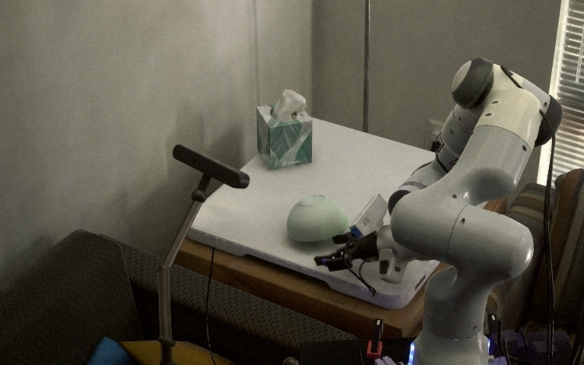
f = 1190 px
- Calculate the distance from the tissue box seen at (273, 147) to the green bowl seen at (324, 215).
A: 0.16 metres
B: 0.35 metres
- B
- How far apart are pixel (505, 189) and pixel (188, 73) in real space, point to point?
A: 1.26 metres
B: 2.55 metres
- A
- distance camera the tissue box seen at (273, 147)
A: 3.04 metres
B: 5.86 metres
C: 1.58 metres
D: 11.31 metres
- A
